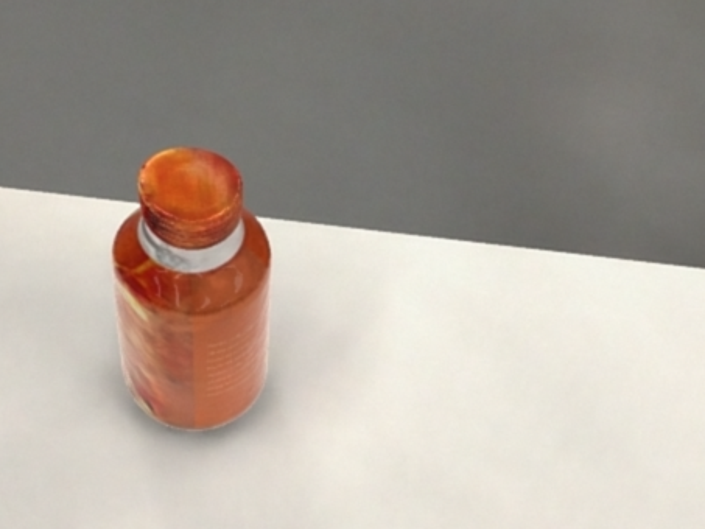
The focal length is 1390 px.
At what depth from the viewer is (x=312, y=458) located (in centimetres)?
60.5

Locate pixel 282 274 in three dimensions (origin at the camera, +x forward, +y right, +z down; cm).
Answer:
(66.8, -3.4, 0.5)

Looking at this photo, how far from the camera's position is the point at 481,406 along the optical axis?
629mm

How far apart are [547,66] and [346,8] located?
301 mm

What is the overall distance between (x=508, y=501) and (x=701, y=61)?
1.530m

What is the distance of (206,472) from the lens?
1.958 feet

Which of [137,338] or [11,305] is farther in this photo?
[11,305]

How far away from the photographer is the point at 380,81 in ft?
6.295

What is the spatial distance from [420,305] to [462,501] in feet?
0.348

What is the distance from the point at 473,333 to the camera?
65.5 cm

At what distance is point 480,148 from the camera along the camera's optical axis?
1.851 meters

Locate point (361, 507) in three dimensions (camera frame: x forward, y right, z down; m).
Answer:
(0.591, 0.004, 0.103)

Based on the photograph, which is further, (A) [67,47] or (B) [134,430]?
(A) [67,47]

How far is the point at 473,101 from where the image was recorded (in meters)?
1.910

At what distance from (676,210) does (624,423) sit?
1226 millimetres

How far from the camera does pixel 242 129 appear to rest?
183.3 cm

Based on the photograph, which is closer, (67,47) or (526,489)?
(526,489)

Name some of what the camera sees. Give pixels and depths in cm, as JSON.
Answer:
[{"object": "bottle", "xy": [207, 374], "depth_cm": 56.6}]
